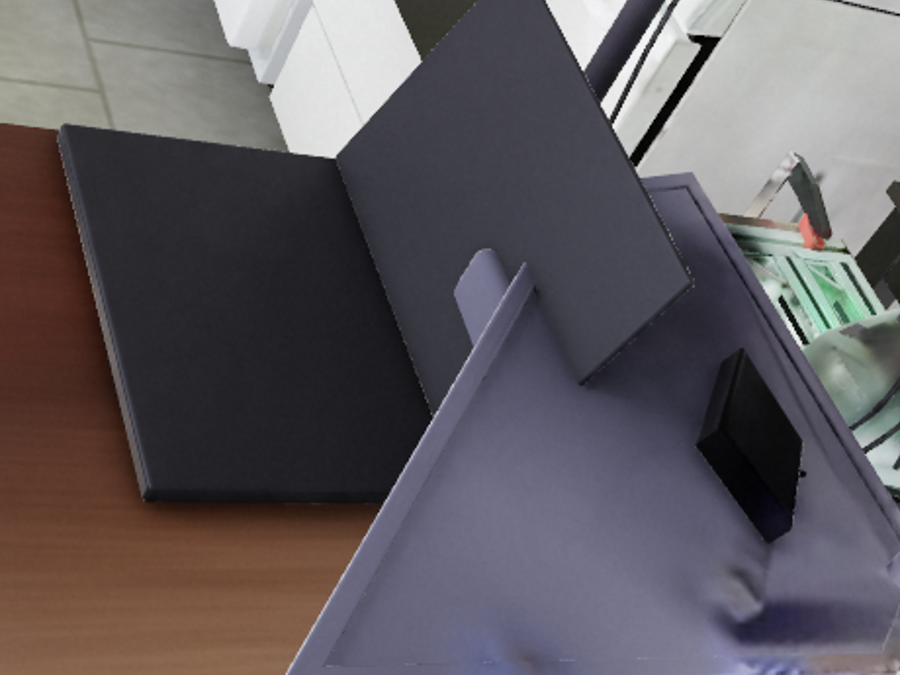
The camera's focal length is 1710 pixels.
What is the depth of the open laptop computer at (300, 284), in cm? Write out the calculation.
Physical size ~ 40.5 cm
Edge pixels: (109, 355), (631, 163)
Size in the image = sqrt((631 - 109)**2 + (355 - 163)**2) = 556 px
Depth = focal length * physical size / size in the image = 1710 * 40.5 / 556 = 124.6 cm
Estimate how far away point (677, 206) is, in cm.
145.9
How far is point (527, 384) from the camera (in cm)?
120.1
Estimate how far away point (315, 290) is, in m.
1.369
